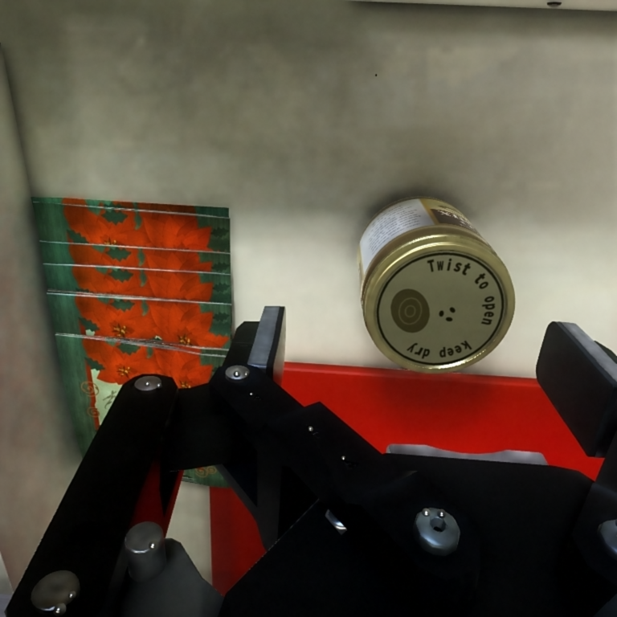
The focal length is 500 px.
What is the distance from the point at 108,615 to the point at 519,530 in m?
0.062

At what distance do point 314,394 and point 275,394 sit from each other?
10.12 inches

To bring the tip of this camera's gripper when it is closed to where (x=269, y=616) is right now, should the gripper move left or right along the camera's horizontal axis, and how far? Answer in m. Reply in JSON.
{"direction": "left", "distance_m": 0.038}

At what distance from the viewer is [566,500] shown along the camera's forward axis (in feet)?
0.285

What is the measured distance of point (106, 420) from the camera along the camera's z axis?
9.9 centimetres

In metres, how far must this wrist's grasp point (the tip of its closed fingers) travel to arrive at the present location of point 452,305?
0.080

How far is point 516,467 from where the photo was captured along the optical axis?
0.305 ft

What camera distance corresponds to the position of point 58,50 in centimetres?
28.3

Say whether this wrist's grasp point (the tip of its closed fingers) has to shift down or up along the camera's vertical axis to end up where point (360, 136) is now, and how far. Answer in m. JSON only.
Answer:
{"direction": "up", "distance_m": 0.106}

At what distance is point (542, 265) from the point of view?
1.058 feet

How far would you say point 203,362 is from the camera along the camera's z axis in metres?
0.347

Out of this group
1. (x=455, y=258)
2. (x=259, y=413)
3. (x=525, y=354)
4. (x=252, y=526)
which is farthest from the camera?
(x=252, y=526)

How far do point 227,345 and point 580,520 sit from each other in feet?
0.951

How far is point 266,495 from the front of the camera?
10.0 cm

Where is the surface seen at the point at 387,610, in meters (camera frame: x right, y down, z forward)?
(0.011, 0.041, 0.068)

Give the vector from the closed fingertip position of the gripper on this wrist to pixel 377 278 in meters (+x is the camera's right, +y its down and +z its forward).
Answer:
(0.000, -0.020, 0.067)

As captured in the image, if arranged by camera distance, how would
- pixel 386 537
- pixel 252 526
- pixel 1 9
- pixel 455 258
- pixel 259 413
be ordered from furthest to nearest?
pixel 252 526 → pixel 1 9 → pixel 455 258 → pixel 259 413 → pixel 386 537

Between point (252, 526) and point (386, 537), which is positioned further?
point (252, 526)

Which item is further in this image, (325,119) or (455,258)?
(325,119)

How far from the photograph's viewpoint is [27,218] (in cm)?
31.8

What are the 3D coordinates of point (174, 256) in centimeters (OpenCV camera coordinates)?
(-8.8, -3.4, 33.0)

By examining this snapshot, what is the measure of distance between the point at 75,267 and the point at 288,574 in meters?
0.311

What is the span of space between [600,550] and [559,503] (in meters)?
0.018

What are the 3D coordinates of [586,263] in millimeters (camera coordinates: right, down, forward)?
(177, -29, 320)

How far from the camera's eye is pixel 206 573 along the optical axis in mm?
466

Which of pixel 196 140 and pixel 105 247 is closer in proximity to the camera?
pixel 196 140

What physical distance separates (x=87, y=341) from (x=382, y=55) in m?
0.267
